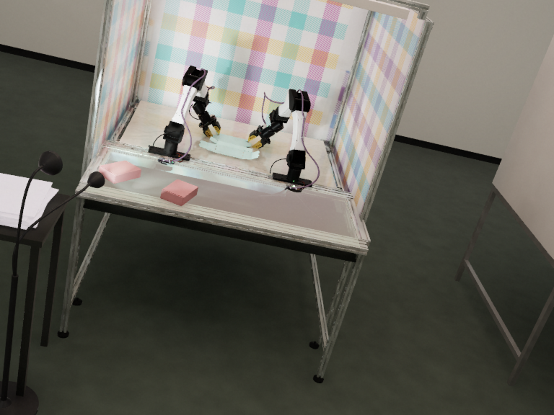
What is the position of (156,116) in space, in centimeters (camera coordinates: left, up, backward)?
(66.4, 50.5, -369.6)

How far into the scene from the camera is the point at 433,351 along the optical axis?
143.99 inches

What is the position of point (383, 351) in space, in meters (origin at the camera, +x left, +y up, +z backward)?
(-0.564, -0.767, -3.542)

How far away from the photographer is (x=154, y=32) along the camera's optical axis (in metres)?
3.749

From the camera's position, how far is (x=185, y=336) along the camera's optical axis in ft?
10.662

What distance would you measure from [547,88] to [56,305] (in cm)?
288.2

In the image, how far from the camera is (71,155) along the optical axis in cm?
477.8

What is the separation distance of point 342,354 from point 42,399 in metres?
1.483

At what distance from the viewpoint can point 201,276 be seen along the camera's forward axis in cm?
377.3

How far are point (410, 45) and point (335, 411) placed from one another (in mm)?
1665

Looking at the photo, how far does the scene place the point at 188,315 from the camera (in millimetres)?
3409

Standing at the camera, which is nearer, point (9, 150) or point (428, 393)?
point (428, 393)

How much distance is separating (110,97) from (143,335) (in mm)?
1132

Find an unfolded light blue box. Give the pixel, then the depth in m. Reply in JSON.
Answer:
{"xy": [231, 149], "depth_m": 3.514}

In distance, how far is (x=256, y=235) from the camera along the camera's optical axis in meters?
2.901

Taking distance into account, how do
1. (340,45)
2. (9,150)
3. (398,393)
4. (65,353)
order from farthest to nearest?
(9,150) > (340,45) > (398,393) > (65,353)

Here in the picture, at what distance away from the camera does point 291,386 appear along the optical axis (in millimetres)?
3111

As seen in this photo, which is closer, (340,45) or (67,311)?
(67,311)

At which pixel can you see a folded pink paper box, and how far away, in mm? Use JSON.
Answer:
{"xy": [184, 193], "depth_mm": 2804}
